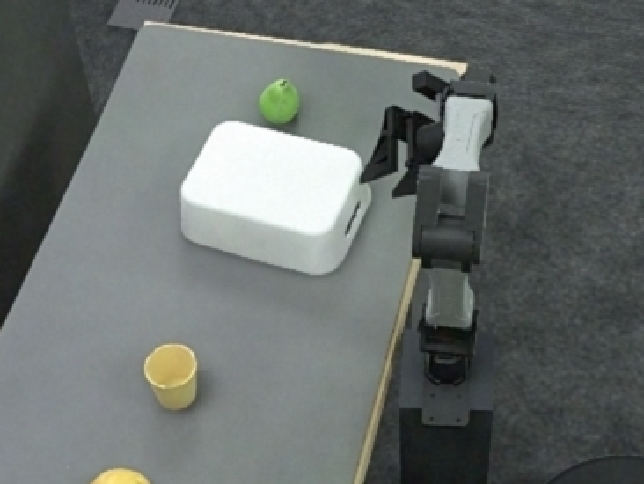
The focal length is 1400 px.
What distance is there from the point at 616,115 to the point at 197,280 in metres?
1.592

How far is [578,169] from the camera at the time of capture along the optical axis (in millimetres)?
3378

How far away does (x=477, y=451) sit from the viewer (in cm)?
218.2

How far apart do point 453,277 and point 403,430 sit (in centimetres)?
37.6

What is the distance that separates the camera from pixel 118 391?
213.9cm

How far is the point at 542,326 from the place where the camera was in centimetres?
310.5

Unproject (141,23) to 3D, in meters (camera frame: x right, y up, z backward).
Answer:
(-0.480, 0.583, -3.761)

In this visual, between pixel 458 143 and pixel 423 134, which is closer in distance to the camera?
pixel 458 143

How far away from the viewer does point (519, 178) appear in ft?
11.059

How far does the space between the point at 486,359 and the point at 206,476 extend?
1.484 feet

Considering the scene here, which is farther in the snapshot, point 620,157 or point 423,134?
point 620,157

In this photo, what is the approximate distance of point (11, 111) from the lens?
2600 mm

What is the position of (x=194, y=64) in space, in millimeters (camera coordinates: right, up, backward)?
(-231, 324, -2556)

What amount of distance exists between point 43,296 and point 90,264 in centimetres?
9.0

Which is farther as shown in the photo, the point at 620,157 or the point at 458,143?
the point at 620,157

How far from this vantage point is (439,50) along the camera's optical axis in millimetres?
3654

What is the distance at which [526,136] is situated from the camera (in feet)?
11.330
